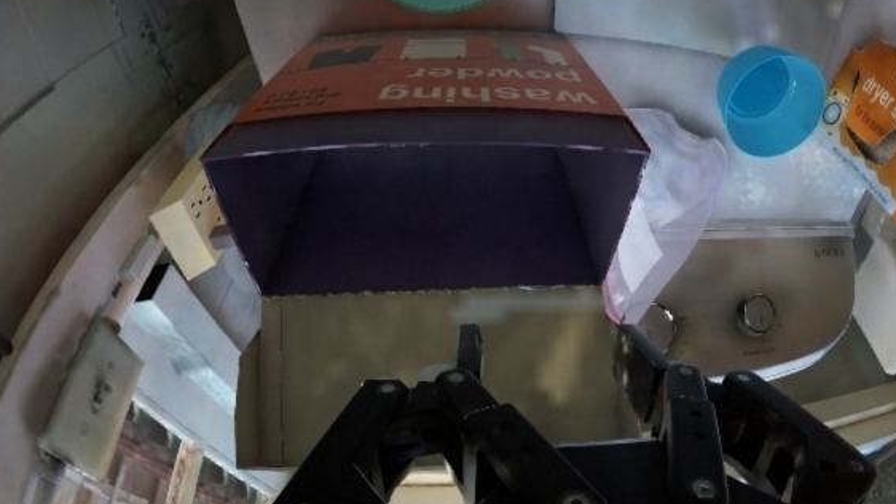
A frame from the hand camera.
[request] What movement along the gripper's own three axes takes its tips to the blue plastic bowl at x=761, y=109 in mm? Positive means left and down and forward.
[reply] (-283, -140, +259)
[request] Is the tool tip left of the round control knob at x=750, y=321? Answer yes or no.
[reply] Yes.
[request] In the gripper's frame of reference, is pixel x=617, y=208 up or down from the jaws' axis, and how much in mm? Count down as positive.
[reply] -43
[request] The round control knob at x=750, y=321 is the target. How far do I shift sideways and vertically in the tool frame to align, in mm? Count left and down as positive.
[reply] (-303, +100)
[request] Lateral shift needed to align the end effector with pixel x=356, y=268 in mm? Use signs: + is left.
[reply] +102
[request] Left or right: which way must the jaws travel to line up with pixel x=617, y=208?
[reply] right
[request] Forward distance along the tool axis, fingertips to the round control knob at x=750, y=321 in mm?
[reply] 254
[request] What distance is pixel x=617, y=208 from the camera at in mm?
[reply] 232
